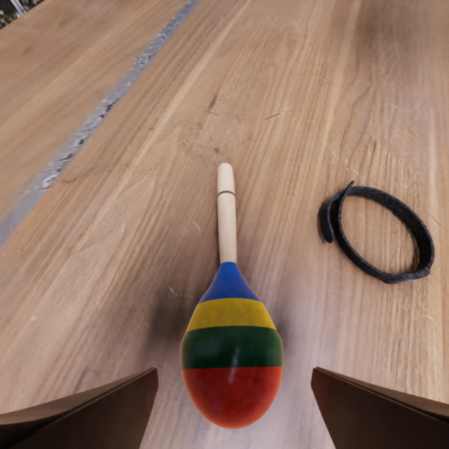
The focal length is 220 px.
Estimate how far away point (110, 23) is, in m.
0.350
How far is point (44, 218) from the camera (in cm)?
20.3
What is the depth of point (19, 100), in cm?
27.5
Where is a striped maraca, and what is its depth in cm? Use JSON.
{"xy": [251, 362], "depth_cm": 10.4}
